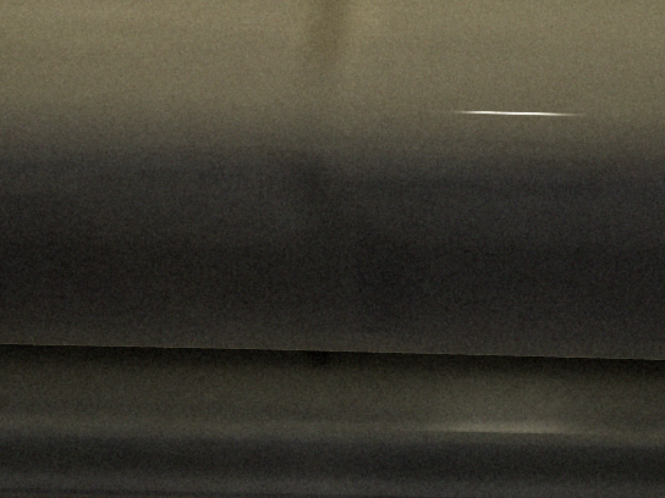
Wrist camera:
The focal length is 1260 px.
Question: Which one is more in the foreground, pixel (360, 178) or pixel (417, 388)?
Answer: Should be pixel (360, 178).

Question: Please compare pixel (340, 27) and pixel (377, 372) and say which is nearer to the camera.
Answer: That's pixel (340, 27).

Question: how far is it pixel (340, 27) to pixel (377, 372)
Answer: approx 6.1cm

